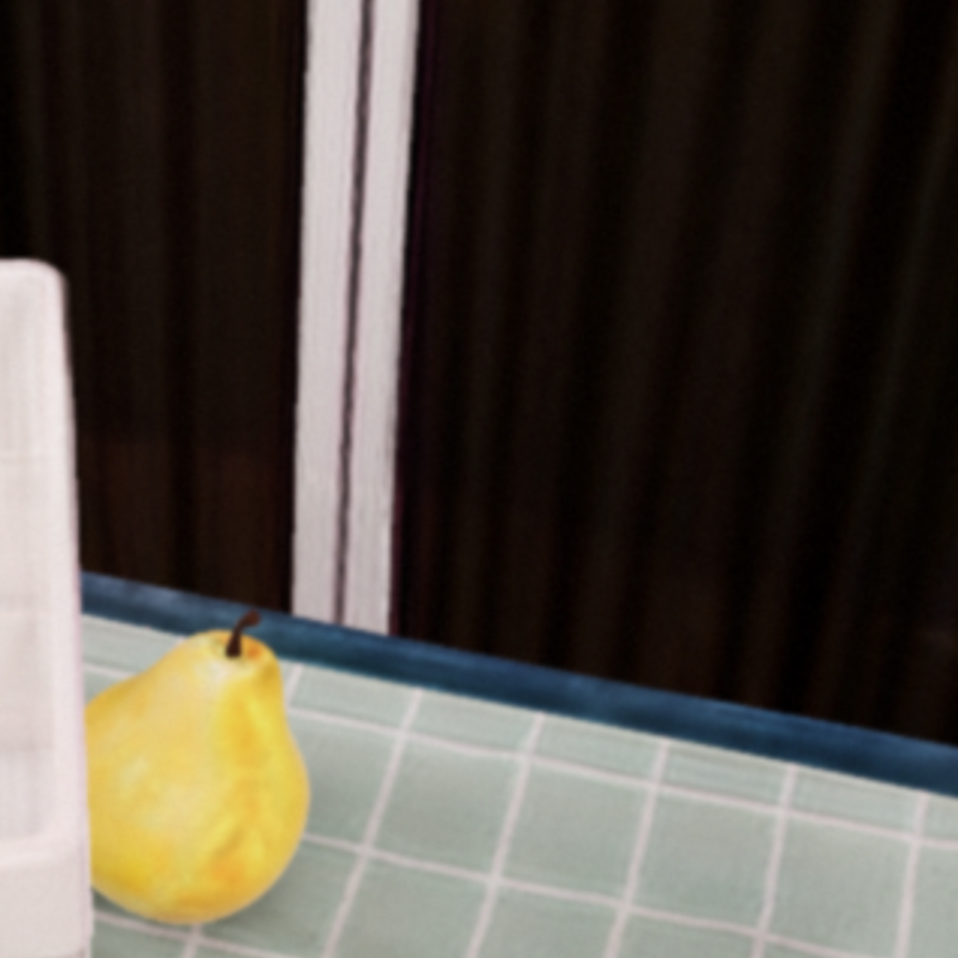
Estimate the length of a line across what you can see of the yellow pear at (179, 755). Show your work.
Real size ≈ 7.6 cm
Edges: (155, 662), (222, 917)
Size in the image = √((222 − 155)² + (917 − 662)²) = 264 px
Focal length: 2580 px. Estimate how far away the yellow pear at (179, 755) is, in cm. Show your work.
Distance = focal length × real size ÷ size in the image = 2580 × 7.6 ÷ 264 = 74.3 cm
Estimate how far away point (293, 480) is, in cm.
103.9
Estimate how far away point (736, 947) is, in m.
0.743
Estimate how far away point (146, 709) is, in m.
0.718
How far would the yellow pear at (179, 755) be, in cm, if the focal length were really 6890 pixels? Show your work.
Distance = focal length × real size ÷ size in the image = 6890 × 7.6 ÷ 264 = 198.3 cm
